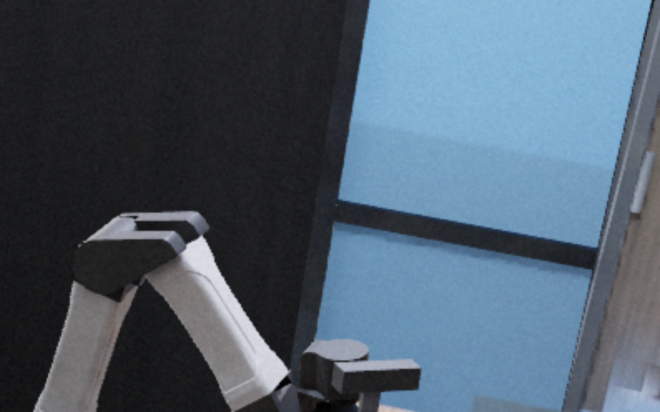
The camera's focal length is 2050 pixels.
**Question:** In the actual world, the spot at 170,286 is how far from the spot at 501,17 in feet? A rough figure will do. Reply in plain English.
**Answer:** Best guess: 5 feet.

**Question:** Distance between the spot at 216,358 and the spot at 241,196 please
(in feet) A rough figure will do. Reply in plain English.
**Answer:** I get 6 feet.

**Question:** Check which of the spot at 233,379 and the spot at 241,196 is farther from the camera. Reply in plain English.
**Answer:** The spot at 241,196.

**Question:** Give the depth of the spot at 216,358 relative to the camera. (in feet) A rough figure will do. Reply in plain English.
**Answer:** The camera is 7 feet from the spot at 216,358.

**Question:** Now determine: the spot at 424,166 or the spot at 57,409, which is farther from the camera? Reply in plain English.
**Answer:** Farther: the spot at 424,166

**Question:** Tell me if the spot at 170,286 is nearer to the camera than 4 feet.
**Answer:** no

